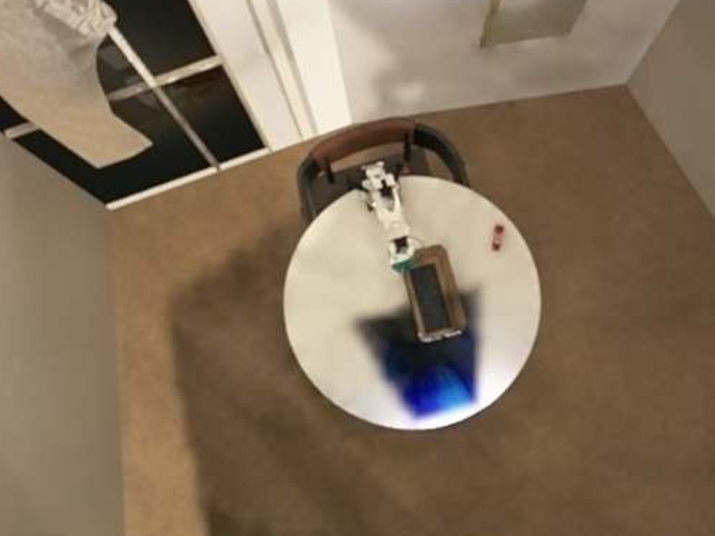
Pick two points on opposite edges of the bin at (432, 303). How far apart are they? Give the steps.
Physical size: about 14.7 cm
Edges: (409, 298), (457, 285)
Size in the image = sqrt((457 - 409)^2 + (298 - 285)^2) = 50 px
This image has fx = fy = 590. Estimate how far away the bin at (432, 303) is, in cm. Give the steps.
Depth = focal length * physical size / size in the image = 590 * 14.7 / 50 = 173.5 cm
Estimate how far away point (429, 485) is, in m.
2.359
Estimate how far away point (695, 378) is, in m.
2.374
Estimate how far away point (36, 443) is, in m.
1.868
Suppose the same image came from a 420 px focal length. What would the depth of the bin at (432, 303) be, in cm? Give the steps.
Depth = focal length * physical size / size in the image = 420 * 14.7 / 50 = 123.5 cm
